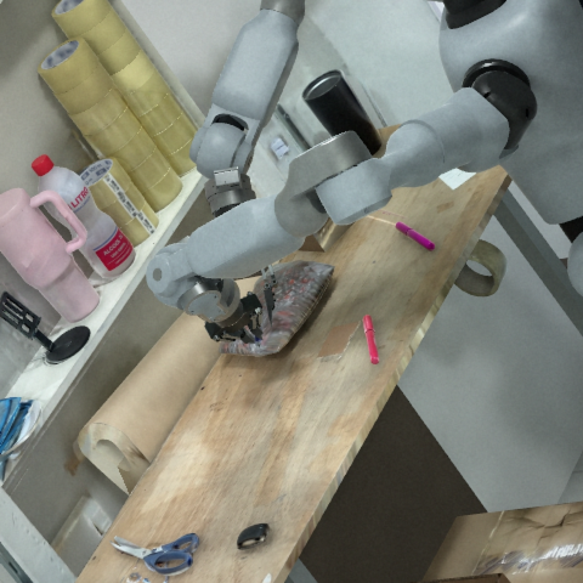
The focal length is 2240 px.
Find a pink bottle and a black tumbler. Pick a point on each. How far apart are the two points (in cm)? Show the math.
Pink bottle: pixel (32, 262), depth ≈ 372.3 cm
Black tumbler: pixel (346, 105), depth ≈ 412.7 cm
Gap across the image ≈ 59.3 cm
Depth gap = 412.7 - 372.3 = 40.4 cm
Total distance = √(gap across the image² + depth gap²) = √(59.3² + 40.4²) = 71.8 cm
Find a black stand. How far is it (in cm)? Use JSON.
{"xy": [67, 340], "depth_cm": 376.0}
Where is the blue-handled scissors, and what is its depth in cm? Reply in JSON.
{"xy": [163, 552], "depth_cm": 347.4}
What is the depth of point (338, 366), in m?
3.654
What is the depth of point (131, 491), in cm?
381.8
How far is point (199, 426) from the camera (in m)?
3.745
